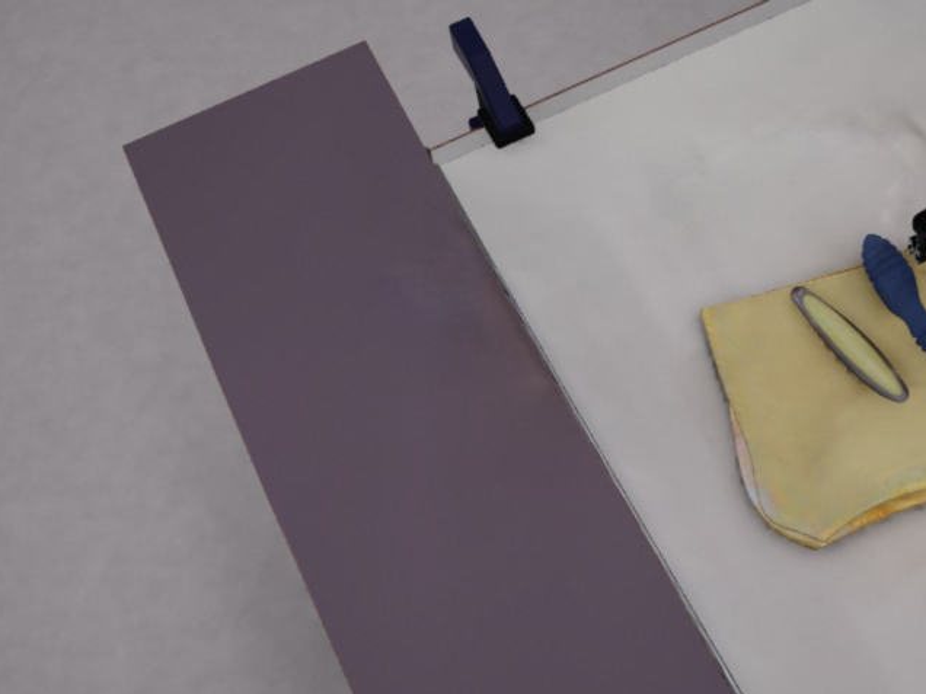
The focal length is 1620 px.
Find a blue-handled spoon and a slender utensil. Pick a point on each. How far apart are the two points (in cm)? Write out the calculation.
Blue-handled spoon: pixel (888, 277), depth ≈ 89.4 cm
Slender utensil: pixel (877, 379), depth ≈ 86.7 cm
Gap across the image ≈ 5.7 cm
Depth gap = 89.4 - 86.7 = 2.7 cm
Distance = √(gap across the image² + depth gap²) = √(5.7² + 2.7²) = 6.3 cm
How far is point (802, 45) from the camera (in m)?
1.017
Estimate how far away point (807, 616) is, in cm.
82.6
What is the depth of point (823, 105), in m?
0.991
